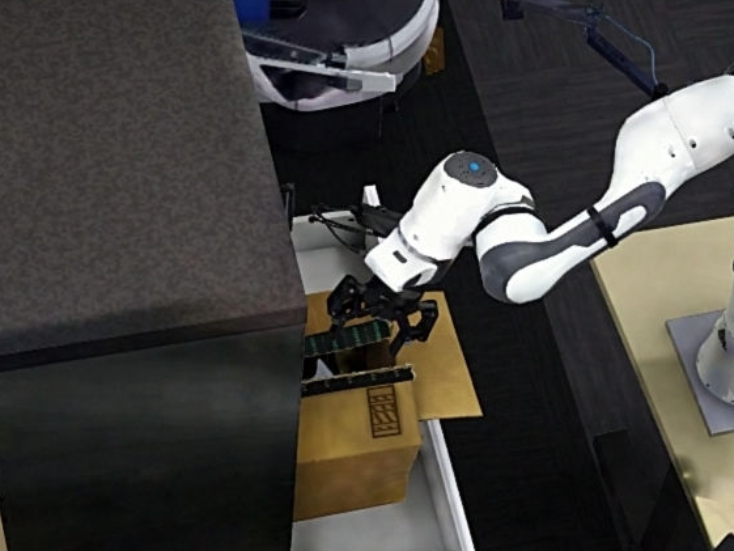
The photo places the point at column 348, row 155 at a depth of 4.39 meters.
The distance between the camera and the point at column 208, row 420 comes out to 2.37 meters.
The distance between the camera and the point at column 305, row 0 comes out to 4.06 meters.
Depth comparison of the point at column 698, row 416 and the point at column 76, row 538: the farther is the point at column 698, row 416.
